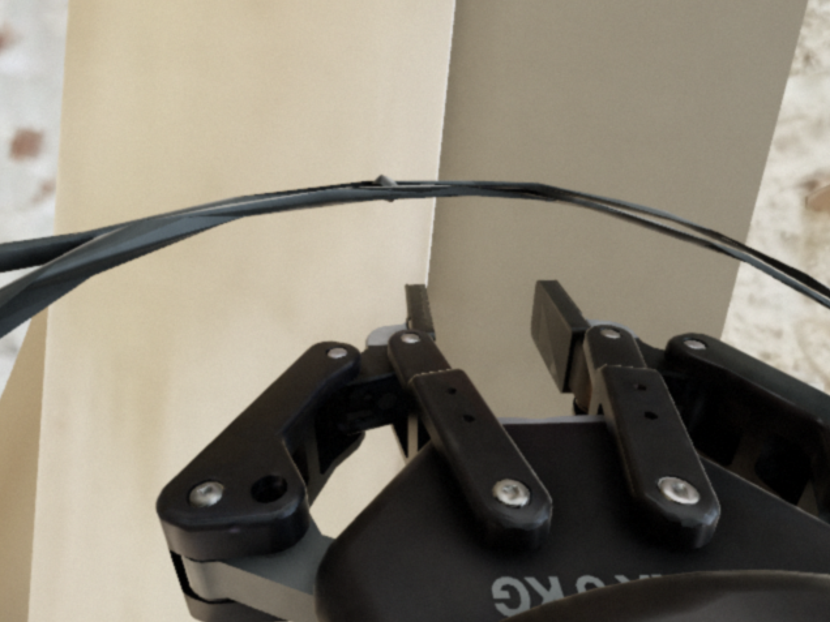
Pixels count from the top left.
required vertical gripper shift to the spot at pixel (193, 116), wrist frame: 5.7 cm up
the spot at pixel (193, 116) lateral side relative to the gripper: Left
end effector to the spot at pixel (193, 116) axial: 6.2 cm
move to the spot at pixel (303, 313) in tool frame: 6.6 cm left, 1.5 cm down, 2.6 cm forward
